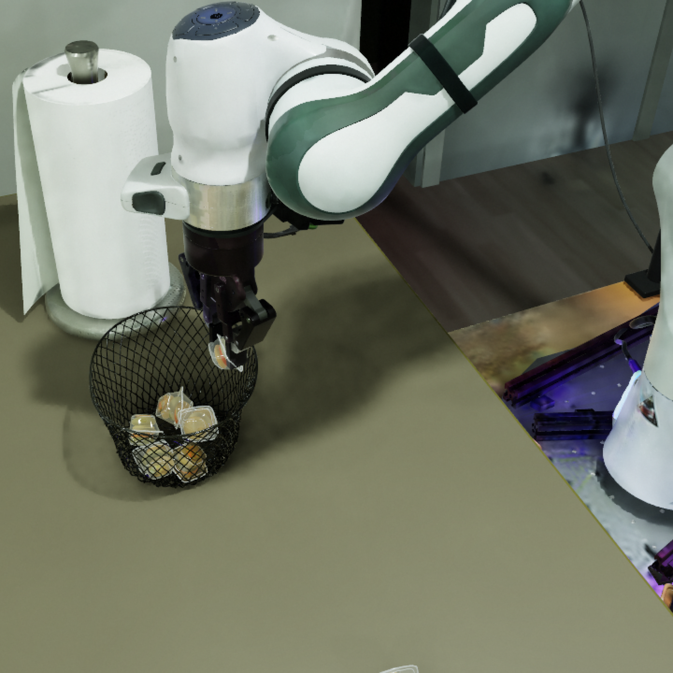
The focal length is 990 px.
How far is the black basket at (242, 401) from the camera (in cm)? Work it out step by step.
Physical size ≈ 17.0 cm
Edge pixels: (89, 369), (241, 417)
Size in pixels = √((241 - 89)² + (417 - 369)²) = 159 px
Distance from the camera = focal length × physical size / size in pixels = 990 × 17.0 / 159 = 105.8 cm
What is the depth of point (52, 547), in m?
0.974
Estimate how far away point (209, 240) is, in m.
0.877
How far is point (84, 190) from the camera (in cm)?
109.8
